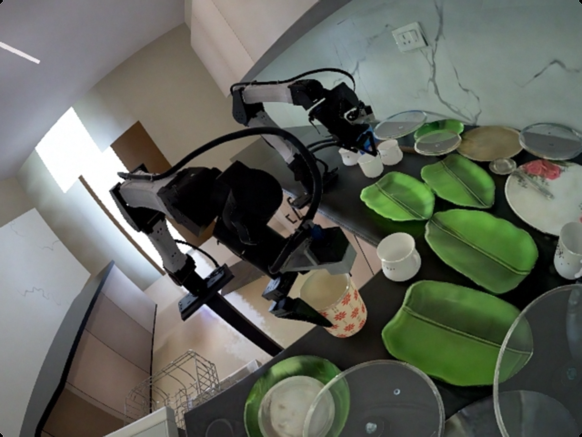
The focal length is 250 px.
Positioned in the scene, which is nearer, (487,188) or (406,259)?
(406,259)

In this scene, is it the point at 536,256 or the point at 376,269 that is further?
the point at 376,269

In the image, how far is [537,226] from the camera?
29.1 cm

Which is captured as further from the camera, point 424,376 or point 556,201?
point 556,201

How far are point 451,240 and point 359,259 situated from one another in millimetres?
457

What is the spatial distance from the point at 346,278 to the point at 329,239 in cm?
14.2

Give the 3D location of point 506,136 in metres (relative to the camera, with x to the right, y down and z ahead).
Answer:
(0.641, -0.244, 0.513)

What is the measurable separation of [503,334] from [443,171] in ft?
1.512

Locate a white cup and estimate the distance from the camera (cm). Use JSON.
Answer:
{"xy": [366, 163], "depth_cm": 70.3}

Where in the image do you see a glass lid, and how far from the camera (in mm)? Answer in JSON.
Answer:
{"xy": [543, 136], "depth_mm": 383}

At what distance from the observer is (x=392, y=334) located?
0.335 m

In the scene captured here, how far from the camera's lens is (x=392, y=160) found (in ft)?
2.351

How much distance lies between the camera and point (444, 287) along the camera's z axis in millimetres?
339

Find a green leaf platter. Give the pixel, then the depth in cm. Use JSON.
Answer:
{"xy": [492, 267], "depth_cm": 31.6}

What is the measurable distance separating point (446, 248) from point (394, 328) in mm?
181

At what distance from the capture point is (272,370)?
38.7 centimetres

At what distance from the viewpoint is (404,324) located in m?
0.344

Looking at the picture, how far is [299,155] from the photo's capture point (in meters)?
0.776

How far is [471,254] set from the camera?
14.21 inches

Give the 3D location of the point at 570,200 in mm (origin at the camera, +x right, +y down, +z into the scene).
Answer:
(558, -35, 267)
